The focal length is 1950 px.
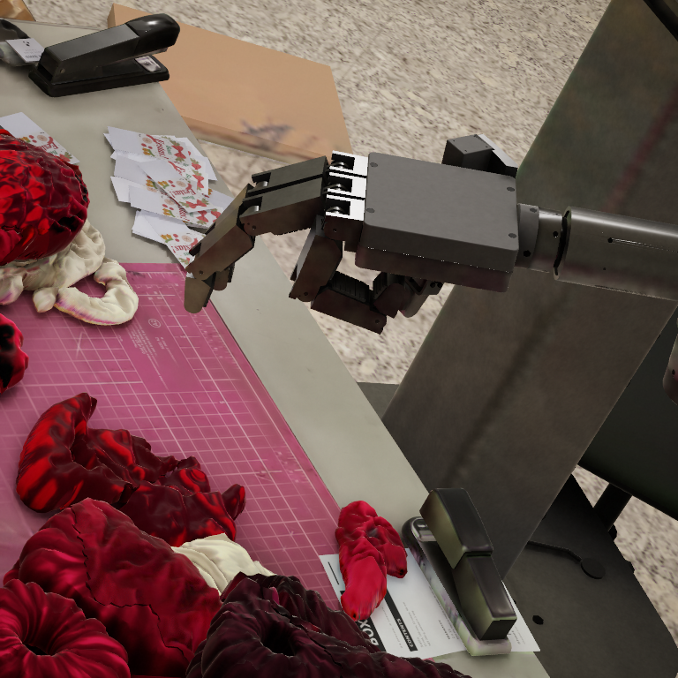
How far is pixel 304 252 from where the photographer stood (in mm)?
1283

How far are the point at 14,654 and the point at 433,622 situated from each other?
0.378 meters

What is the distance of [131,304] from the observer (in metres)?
1.539

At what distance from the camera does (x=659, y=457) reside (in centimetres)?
212.9

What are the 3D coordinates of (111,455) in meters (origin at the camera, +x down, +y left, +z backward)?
(0.082, 0.161, -1.384)

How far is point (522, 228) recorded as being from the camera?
128.1 centimetres

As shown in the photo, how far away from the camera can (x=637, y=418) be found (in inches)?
85.33

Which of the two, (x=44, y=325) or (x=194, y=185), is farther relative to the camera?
(x=194, y=185)

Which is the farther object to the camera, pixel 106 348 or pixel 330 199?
pixel 106 348

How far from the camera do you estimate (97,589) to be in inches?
46.81

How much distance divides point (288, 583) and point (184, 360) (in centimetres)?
36.1

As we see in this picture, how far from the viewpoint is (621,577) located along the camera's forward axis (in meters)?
2.084

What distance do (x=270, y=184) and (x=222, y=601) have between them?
28.4 centimetres

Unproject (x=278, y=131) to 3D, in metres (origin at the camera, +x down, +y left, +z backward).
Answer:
(-0.353, 0.103, -3.336)

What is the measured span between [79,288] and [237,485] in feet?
0.805

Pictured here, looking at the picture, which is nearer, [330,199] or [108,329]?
[330,199]

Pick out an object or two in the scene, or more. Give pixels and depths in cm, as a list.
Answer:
- large black stapler (97, 62): 177.5 cm
- red scrunchie (365, 544): 141.2 cm

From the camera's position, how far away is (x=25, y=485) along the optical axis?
132.6 cm
